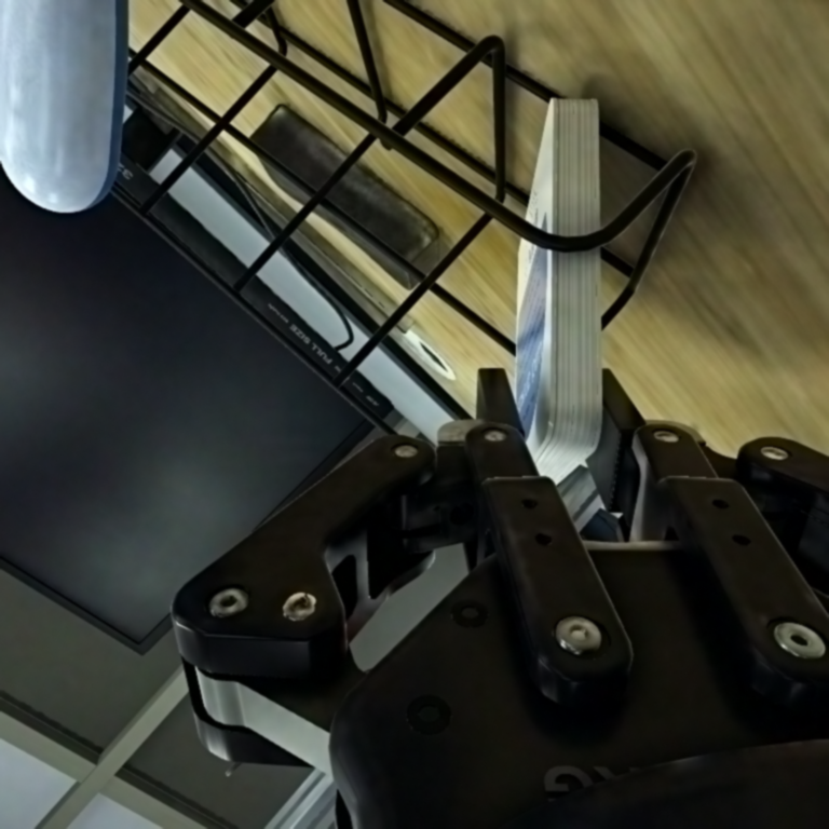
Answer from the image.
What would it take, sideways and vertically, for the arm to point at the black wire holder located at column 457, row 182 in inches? left 1.0 inches and up 2.1 inches
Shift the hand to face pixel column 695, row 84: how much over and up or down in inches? right 1.3 inches and up 3.0 inches
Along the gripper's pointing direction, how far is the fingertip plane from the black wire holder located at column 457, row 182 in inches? 0.7 inches
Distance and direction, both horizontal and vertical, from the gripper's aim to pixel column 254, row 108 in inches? left 6.0 inches and up 2.6 inches
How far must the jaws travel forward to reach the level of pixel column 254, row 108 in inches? 12.1 inches
